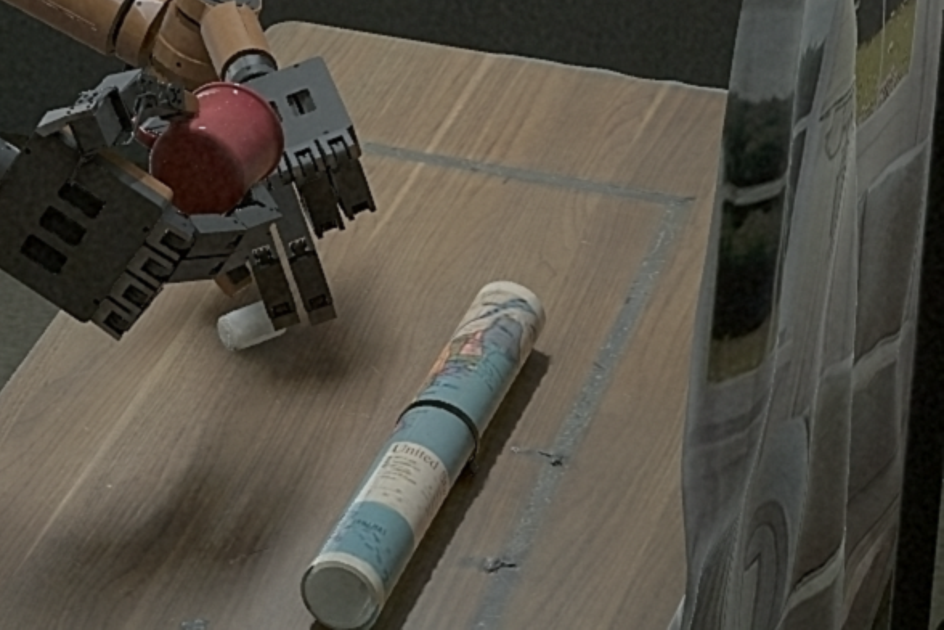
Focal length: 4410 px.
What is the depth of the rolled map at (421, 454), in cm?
346.1
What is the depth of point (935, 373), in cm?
271.3
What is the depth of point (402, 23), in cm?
552.0
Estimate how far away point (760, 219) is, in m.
2.68
